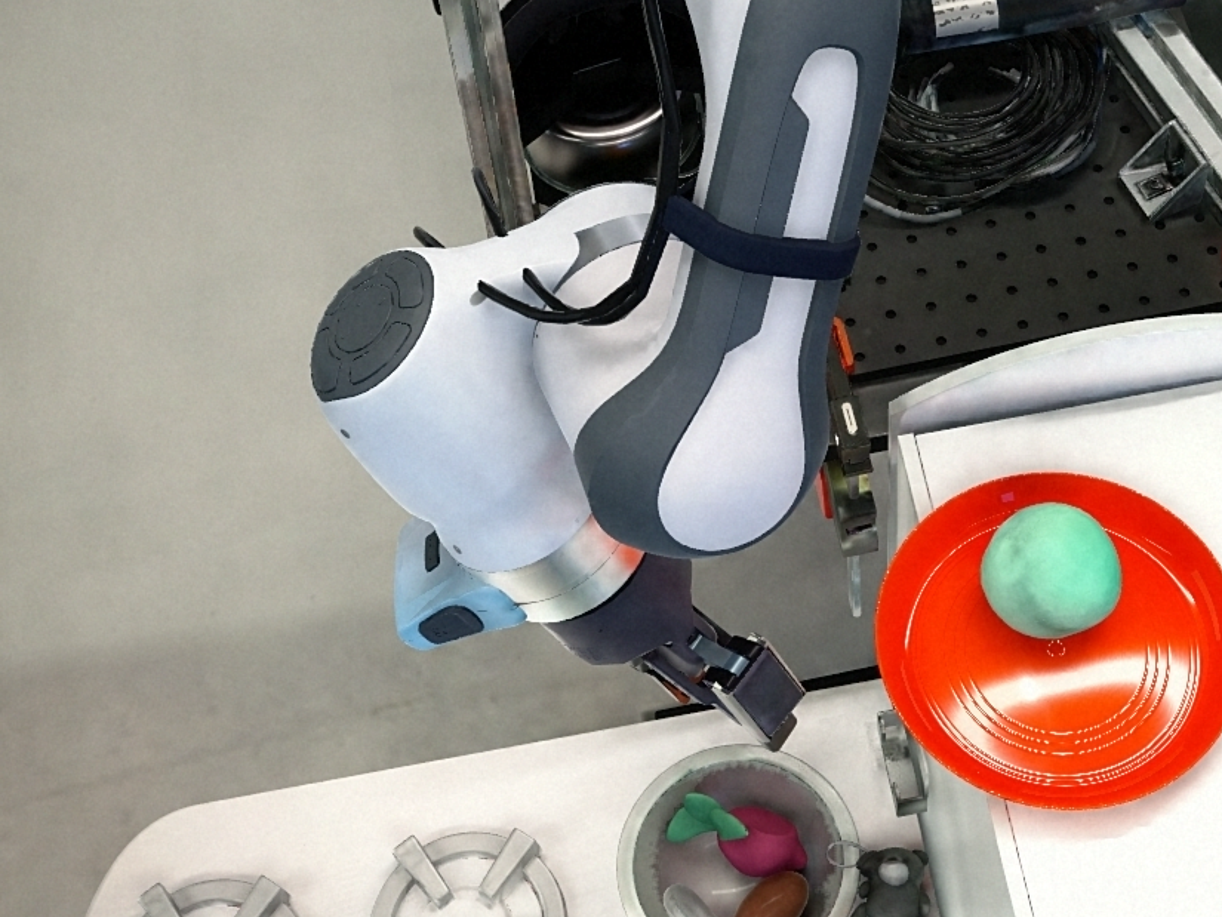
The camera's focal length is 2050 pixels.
Question: Measured side to side, is the green toy seen at (1027, 557) larger than 0.04 m? Return a boolean.
Answer: True

Question: Quick one: depth of the magenta toy seen at (742, 831) in m? Roughly is fine.
Answer: 1.4 m.

Question: Estimate how far the grey toy animal seen at (885, 870) lies from the brown oval toy seen at (770, 905) in the physical scene. In m, please. Roughly is fine.
Answer: 0.1 m.

Question: distance camera the brown oval toy seen at (770, 905)
In m, please. Roughly is fine.
Answer: 1.4 m.

Question: Find the distance between the green toy seen at (1027, 557) and the magenta toy seen at (742, 831). In m, please. Roughly is fine.
Answer: 0.4 m.

